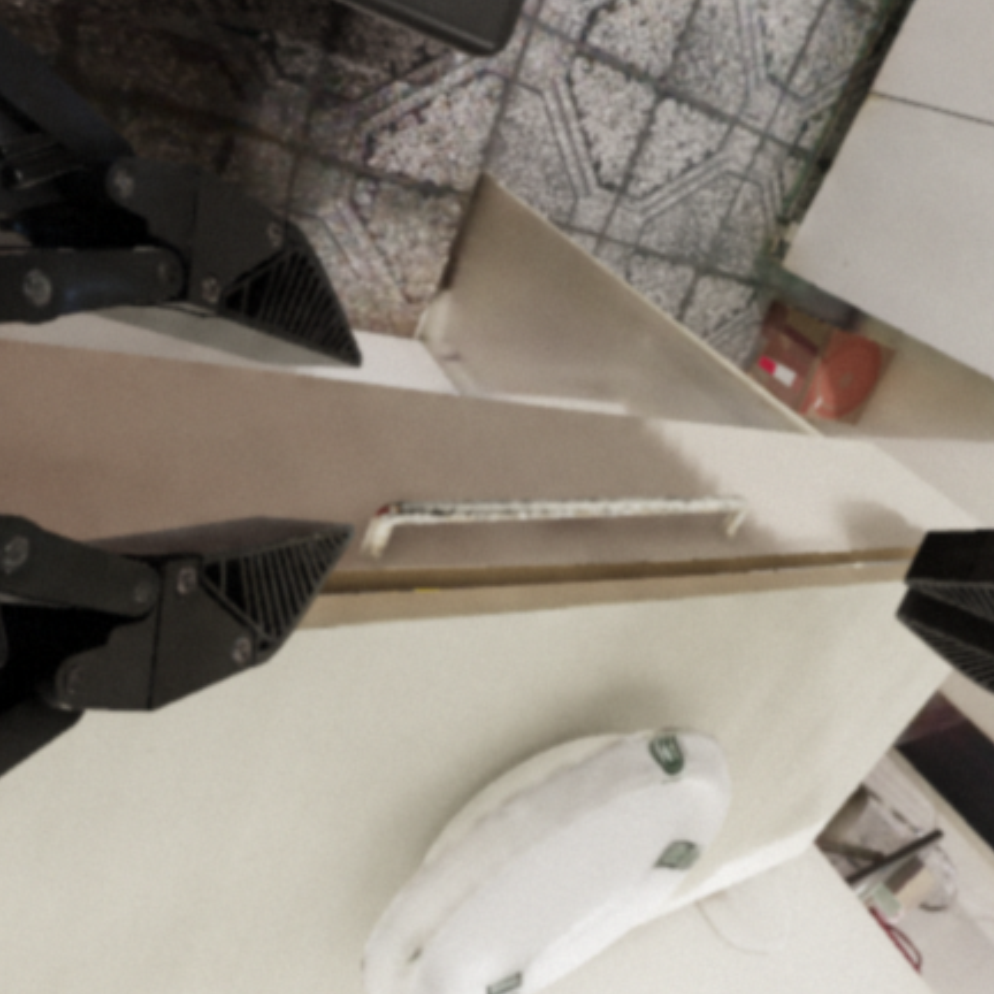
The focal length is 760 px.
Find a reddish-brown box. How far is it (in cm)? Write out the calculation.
Location: (790, 339)
Edge pixels: (757, 345), (874, 393)
Span in the image = sqrt((874 - 757)^2 + (393 - 345)^2) = 126 px
Physical span ≈ 33.3 cm
Depth = focal length * physical span / span in the image = 760 * 33.3 / 126 = 200.9 cm
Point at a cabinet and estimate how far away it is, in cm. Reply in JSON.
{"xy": [976, 222], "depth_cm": 137.6}
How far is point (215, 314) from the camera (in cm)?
13.5
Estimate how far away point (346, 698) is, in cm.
28.2
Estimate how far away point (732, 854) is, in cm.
63.8
